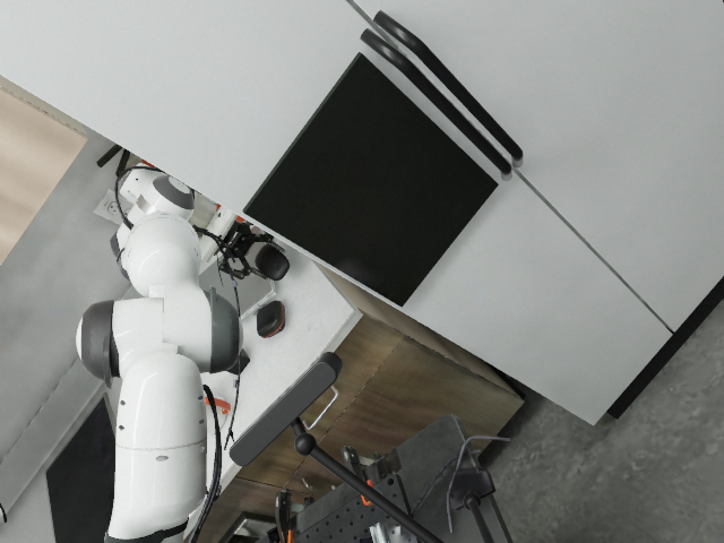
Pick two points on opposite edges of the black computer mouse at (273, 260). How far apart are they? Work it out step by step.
Actual span: about 6.0 cm
Edge pixels: (262, 272), (281, 253)
Apparent span = sqrt((281 - 262)^2 + (272 - 253)^2) = 27 px
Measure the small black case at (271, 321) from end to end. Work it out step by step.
Actual span: about 7.8 cm
Edge pixels: (271, 300), (271, 336)
Apparent span = 336 - 300 = 36 px
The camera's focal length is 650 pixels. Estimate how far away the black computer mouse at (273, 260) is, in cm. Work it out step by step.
Distance = focal length * actual span / apparent span = 650 * 6.0 / 27 = 144.4 cm
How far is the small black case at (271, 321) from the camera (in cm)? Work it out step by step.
Distance = focal length * actual span / apparent span = 650 * 7.8 / 36 = 140.8 cm
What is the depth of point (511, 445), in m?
1.90
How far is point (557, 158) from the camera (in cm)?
111.0
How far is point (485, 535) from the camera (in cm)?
84.9
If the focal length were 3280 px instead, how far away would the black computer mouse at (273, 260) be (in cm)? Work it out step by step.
Distance = focal length * actual span / apparent span = 3280 * 6.0 / 27 = 728.9 cm
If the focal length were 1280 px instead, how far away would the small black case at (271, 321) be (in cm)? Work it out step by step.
Distance = focal length * actual span / apparent span = 1280 * 7.8 / 36 = 277.3 cm
